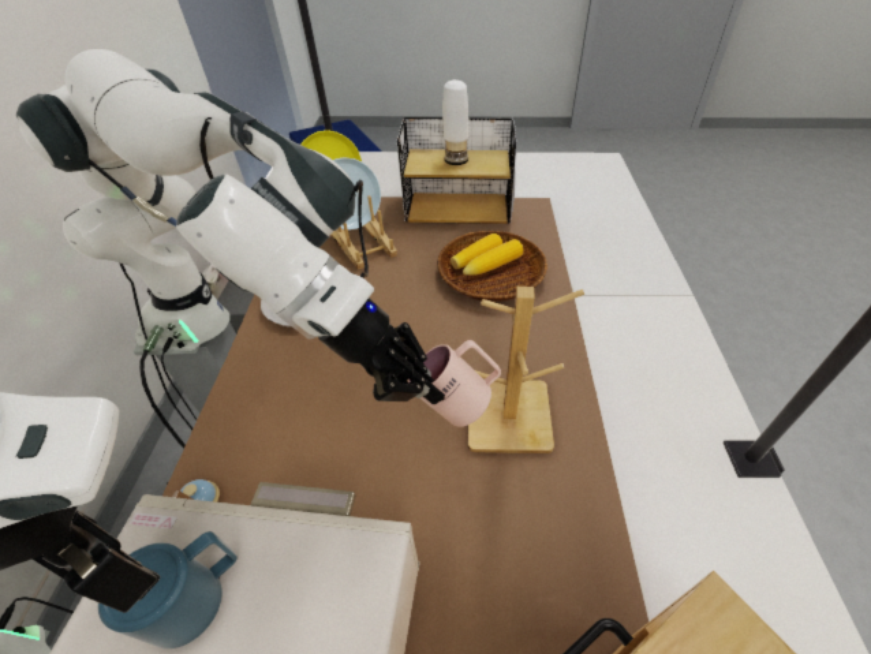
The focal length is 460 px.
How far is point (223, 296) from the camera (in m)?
1.97
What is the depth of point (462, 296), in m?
1.16
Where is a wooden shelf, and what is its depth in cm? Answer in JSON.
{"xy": [444, 183], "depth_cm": 147.5}
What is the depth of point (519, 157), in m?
1.70
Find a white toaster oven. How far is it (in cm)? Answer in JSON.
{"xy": [340, 572], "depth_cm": 54.6}
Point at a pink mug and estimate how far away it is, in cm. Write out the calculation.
Location: (460, 406)
Edges: (434, 409), (481, 349)
Size in pixels = √((481 - 434)² + (409 - 349)²) = 76 px
Real size ≈ 10.5 cm
Distance = focal length × real size / size in pixels = 460 × 10.5 / 76 = 63.6 cm
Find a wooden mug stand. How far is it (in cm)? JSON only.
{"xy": [515, 430], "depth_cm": 88.7}
